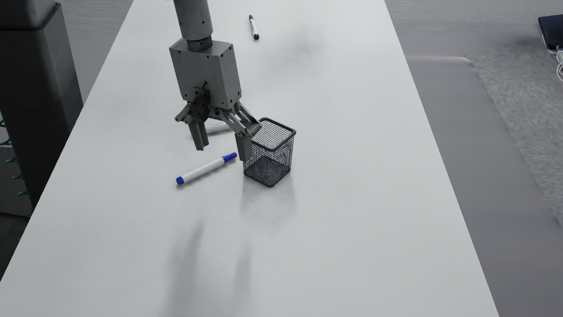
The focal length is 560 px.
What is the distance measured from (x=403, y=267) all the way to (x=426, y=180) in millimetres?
234

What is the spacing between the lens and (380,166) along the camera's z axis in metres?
1.112

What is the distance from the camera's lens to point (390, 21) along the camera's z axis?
5.340ft

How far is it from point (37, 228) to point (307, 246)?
45.7 centimetres

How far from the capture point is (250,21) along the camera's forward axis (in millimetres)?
1562

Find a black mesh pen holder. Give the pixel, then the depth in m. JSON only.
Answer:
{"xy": [274, 173], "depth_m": 1.077}

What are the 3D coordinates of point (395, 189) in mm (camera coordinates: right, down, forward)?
(215, 59, 1060)

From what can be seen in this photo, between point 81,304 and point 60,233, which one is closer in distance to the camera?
point 81,304

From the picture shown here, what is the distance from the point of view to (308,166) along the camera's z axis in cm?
110.3

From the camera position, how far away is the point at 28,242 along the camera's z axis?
0.925m

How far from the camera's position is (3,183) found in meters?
1.610

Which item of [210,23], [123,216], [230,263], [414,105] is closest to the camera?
[210,23]

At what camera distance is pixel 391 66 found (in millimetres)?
1421

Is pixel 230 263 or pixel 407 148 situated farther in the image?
pixel 407 148

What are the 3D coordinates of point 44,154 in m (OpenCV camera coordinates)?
(-0.549, -0.008, 1.304)

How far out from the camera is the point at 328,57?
1447 mm

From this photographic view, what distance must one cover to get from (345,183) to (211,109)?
0.316m

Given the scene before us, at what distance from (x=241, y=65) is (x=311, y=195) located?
49.2 centimetres
